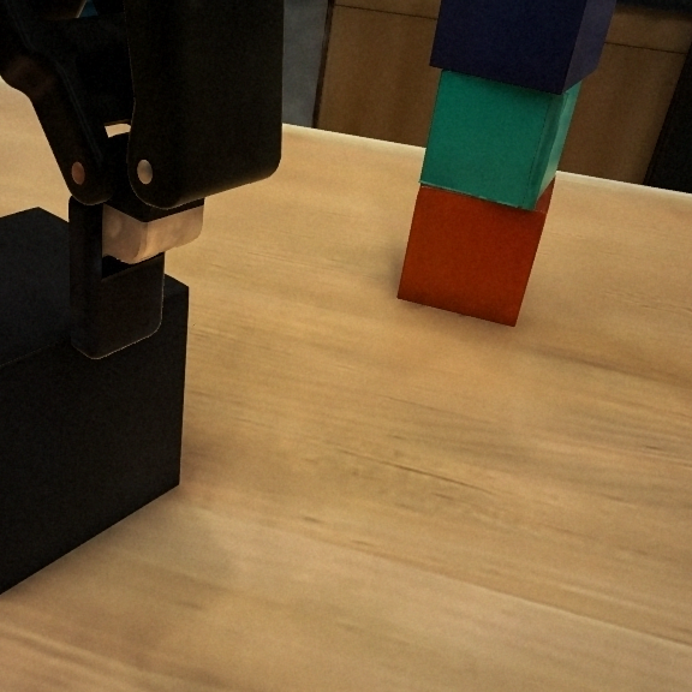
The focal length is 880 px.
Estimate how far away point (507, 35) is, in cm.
30.6
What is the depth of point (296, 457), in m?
0.281
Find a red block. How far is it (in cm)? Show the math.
Position in the image: (488, 256)
Edges: (412, 220), (536, 251)
Size in the image = √((536 − 412)² + (251 − 220)²) = 128 px
Actual size ≈ 5.0 cm
Depth = focal length × actual size / size in the image = 880 × 5.0 / 128 = 34.4 cm
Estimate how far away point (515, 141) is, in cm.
32.3
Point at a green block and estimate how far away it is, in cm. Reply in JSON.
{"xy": [523, 145], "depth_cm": 32.3}
